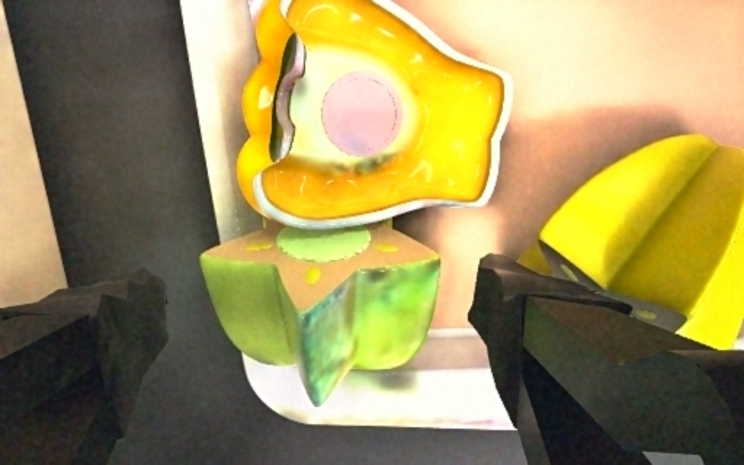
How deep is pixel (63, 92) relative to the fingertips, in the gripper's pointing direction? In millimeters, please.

33

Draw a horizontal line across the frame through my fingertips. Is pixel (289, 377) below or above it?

Below.

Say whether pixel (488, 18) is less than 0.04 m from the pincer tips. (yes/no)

No.

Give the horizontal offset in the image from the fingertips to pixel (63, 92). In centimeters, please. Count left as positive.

6.5

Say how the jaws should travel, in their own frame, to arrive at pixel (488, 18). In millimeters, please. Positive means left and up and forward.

-38, 55, 32

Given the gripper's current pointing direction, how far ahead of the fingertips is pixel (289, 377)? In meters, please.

0.008

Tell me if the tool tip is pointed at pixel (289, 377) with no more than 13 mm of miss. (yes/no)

No.

